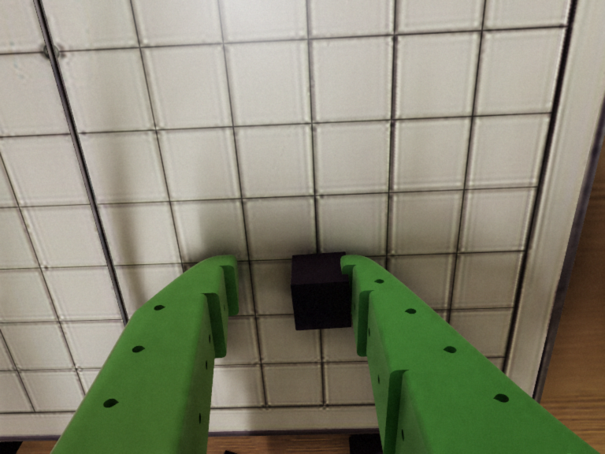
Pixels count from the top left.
### The spot at (40, 366) and the spot at (208, 75): which of them is farther from the lens? Return JSON.
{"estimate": "spot at (40, 366)"}

### I want to know how far the black cube located at (312, 288) is from the camera. (in centimetres) Return JSON.
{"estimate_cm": 9.1}

### Does the spot at (387, 280) or the spot at (42, 404) sit farther from the camera? Return JSON.
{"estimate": "spot at (42, 404)"}

### Measure how far the black cube located at (312, 288) and the spot at (40, 366) are from each other. (in centimetres) Return JSON.
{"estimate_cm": 7.0}

